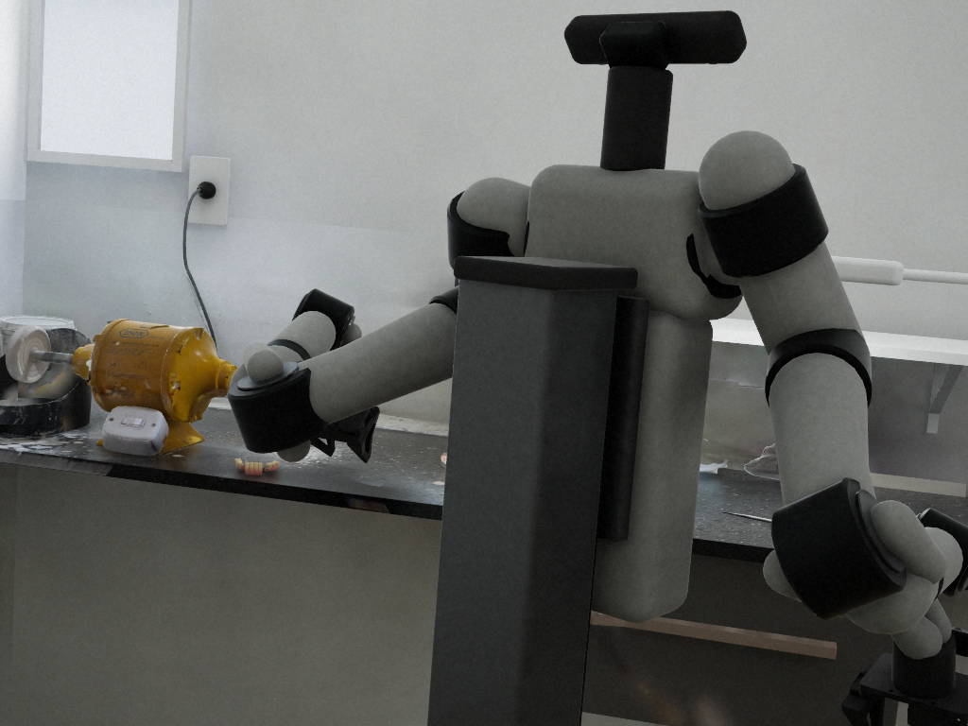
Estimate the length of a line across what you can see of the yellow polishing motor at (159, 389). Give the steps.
Real size ≈ 19.1 cm
Edges: (86, 381), (219, 397)
Size in pixels = √((219 - 86)² + (397 - 381)²) = 134 px
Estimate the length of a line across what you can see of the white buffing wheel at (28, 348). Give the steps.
Real size ≈ 8.7 cm
Edges: (28, 325), (28, 382)
Size in pixels = 382 - 325 = 57 px
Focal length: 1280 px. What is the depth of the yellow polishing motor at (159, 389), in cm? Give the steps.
Distance = focal length · real size / size in pixels = 1280 · 19.1 / 134 = 182.4 cm
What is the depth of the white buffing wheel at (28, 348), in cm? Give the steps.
Distance = focal length · real size / size in pixels = 1280 · 8.7 / 57 = 195.4 cm
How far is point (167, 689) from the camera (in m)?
2.32
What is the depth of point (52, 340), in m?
2.03
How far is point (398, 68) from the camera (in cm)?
209.1
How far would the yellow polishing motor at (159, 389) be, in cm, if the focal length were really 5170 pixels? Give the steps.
Distance = focal length · real size / size in pixels = 5170 · 19.1 / 134 = 736.9 cm
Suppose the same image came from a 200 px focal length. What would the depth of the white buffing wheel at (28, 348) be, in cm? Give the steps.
Distance = focal length · real size / size in pixels = 200 · 8.7 / 57 = 30.5 cm
